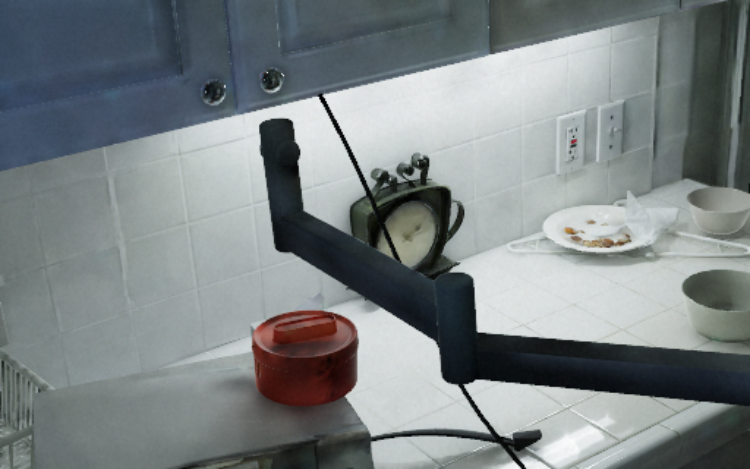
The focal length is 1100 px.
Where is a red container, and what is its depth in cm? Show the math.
Location: (318, 340)
Endpoints: (253, 358), (357, 358)
Size in pixels = 357 − 253 = 104 px
Real size ≈ 11.7 cm
Distance from the camera = focal length × real size ÷ size in pixels = 1100 × 11.7 ÷ 104 = 123.8 cm
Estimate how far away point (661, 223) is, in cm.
204.5
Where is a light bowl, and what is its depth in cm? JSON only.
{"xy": [717, 208], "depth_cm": 211.4}
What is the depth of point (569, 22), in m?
1.563
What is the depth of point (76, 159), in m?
1.538
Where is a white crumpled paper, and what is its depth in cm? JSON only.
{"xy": [649, 217], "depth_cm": 200.1}
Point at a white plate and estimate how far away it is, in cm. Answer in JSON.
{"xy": [555, 227], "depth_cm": 206.9}
